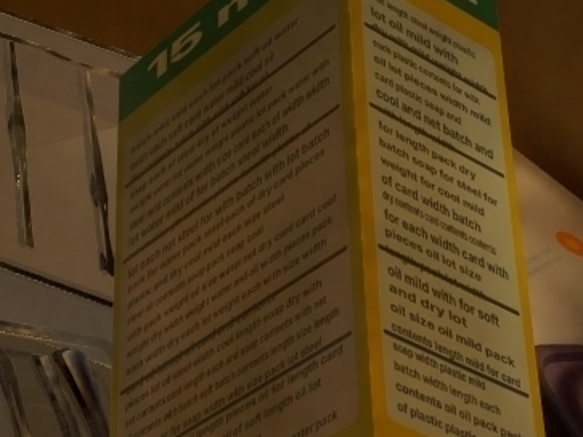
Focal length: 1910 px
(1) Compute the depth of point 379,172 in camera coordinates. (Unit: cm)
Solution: 20.3 centimeters
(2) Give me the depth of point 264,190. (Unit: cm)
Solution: 21.4 centimeters
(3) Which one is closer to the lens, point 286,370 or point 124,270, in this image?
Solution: Point 286,370
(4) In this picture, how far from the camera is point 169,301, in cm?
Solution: 22.1 centimeters
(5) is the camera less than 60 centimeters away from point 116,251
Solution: Yes
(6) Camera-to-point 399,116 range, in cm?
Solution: 21.1 centimeters
